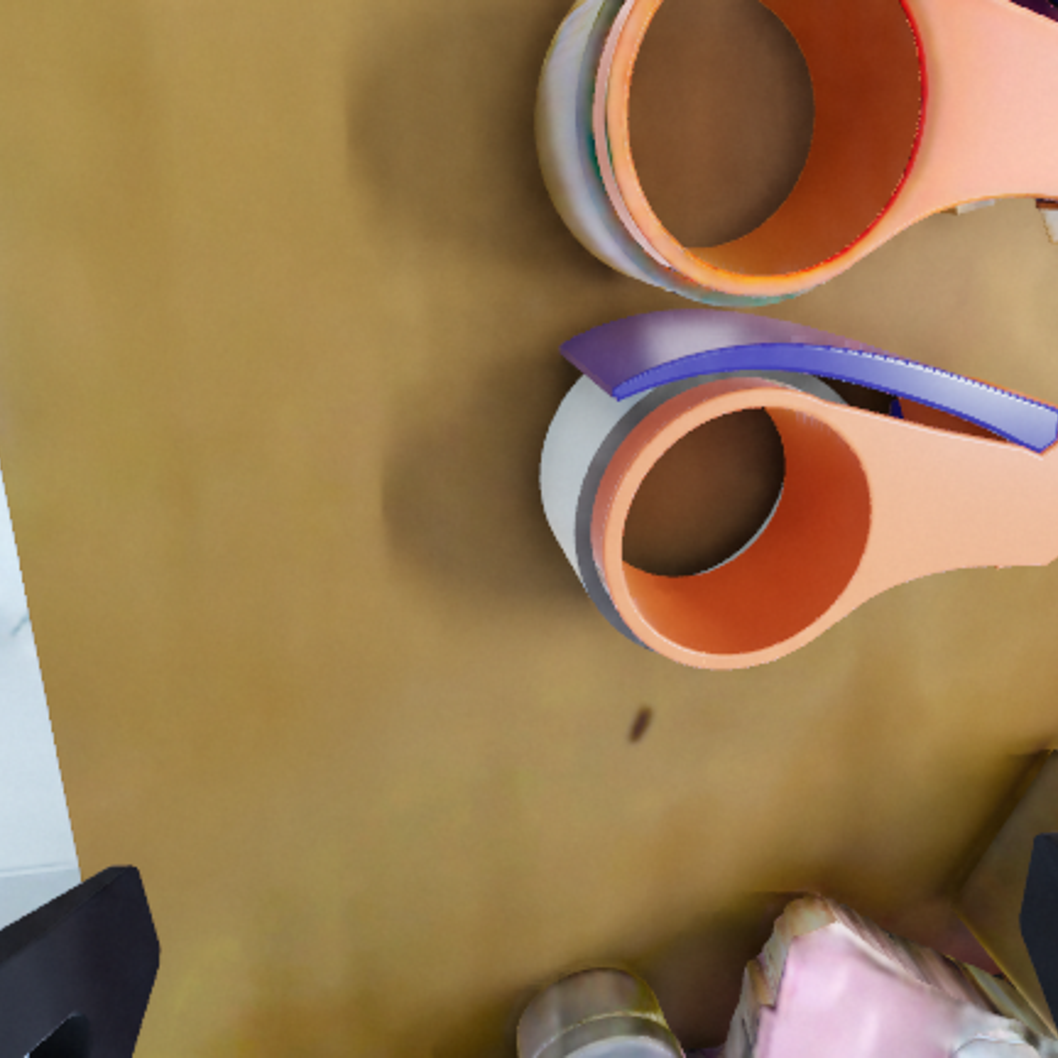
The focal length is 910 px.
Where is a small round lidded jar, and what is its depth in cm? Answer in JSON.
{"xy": [574, 1000], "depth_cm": 33.7}
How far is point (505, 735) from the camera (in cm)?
30.6
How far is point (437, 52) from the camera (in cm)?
22.8
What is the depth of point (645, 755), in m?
0.322
